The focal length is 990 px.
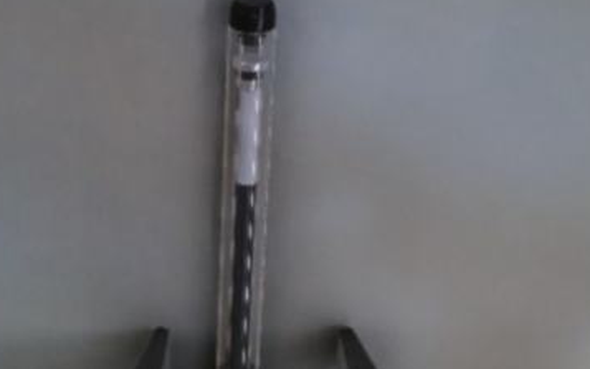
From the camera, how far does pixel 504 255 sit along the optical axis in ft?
0.687

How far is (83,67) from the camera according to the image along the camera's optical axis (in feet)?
0.599

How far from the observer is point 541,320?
0.218m

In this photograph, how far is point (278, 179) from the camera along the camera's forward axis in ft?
0.646

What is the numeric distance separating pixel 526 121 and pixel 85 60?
86 mm

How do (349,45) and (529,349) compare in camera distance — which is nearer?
(349,45)

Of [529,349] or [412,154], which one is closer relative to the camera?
[412,154]

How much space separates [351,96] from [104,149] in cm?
4.9

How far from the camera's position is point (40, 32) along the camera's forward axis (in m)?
0.179

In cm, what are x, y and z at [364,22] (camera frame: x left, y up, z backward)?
(-1.3, 3.0, -18.3)

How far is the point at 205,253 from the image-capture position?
0.204 meters

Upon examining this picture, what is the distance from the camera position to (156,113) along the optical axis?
0.188m

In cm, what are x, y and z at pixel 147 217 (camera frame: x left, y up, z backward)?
(2.9, -0.7, -19.8)

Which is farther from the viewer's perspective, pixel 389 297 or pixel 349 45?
pixel 389 297

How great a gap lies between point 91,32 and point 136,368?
65 millimetres

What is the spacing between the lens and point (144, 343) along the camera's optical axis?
212 millimetres

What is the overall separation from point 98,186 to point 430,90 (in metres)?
0.067
